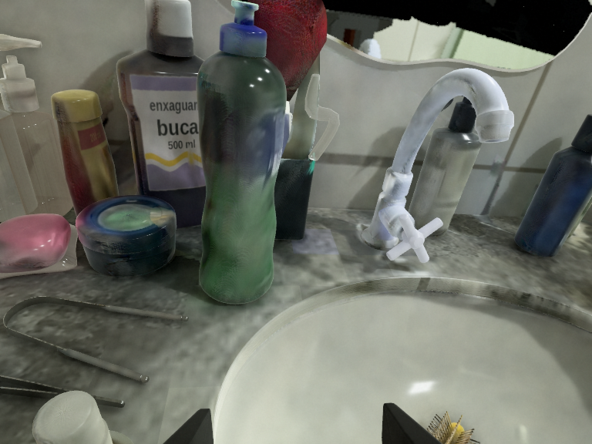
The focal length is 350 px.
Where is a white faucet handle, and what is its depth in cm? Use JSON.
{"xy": [412, 235], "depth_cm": 32.4}
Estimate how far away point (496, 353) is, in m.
0.37
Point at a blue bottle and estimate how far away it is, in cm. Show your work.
Location: (572, 174)
Edges: (534, 254), (584, 151)
Size in pixels = √((584 - 534)² + (254 - 151)²) = 114 px
True size ≈ 12.1 cm
Distance from the camera = focal length · true size / size in pixels = 350 · 12.1 / 114 = 37.1 cm
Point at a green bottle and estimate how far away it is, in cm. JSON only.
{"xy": [230, 129], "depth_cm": 21.4}
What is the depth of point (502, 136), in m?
0.23
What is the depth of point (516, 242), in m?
0.42
